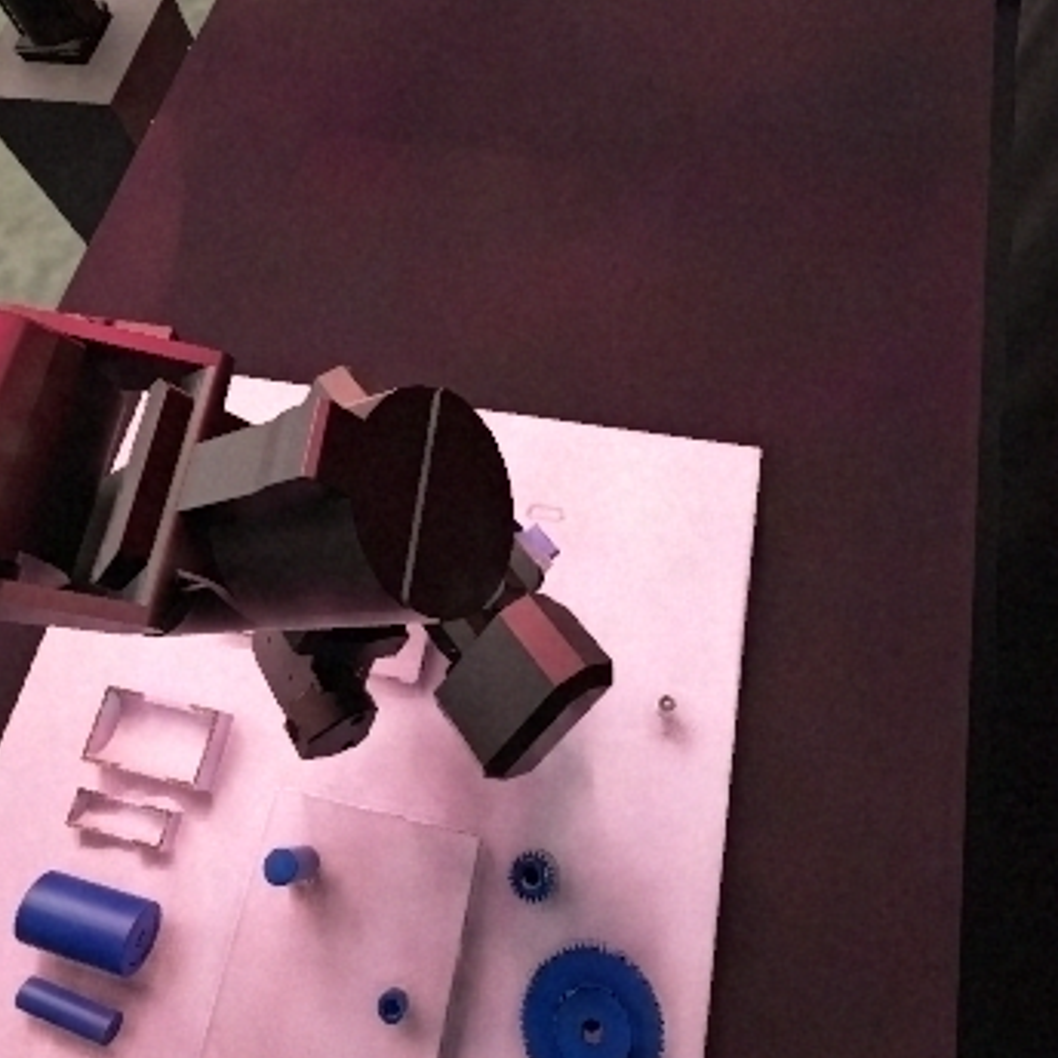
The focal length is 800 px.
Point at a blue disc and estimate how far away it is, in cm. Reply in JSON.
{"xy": [607, 985], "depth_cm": 35.2}
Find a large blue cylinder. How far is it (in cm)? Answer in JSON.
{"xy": [78, 927], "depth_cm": 36.9}
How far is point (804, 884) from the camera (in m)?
0.37
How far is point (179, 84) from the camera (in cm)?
63.9
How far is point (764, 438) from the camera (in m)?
0.46
